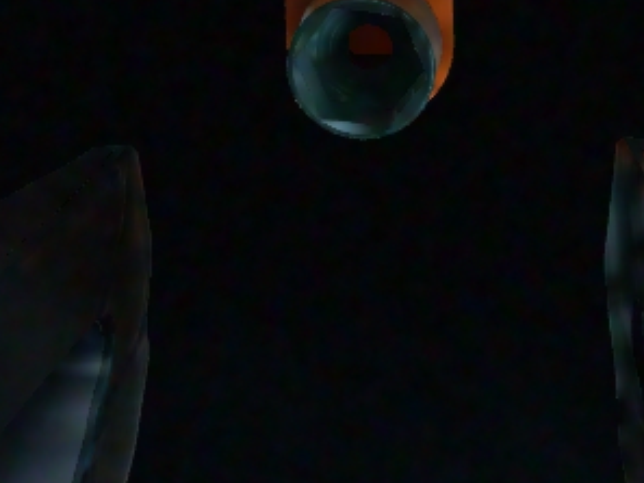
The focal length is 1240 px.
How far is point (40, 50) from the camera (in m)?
0.158
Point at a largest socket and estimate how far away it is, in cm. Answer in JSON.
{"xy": [387, 3], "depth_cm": 12.6}
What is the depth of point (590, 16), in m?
0.157
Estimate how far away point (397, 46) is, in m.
0.137
